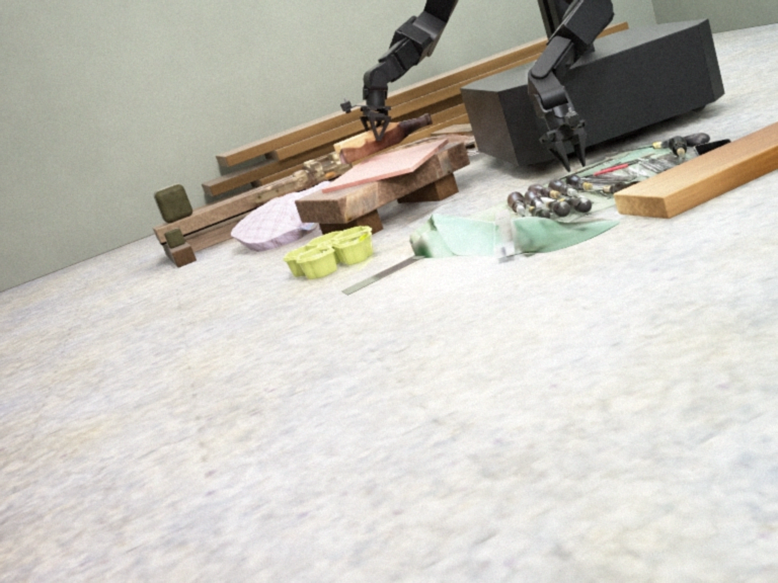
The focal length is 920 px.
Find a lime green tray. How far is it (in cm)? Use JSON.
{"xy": [346, 251], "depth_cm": 219.2}
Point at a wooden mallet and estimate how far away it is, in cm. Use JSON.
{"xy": [394, 130], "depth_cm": 272.0}
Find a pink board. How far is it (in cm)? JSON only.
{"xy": [408, 158], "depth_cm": 254.4}
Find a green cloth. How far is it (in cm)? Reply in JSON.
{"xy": [439, 240], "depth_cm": 203.2}
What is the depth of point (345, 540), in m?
1.001
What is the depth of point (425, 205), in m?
2.601
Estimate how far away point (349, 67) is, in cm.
408.8
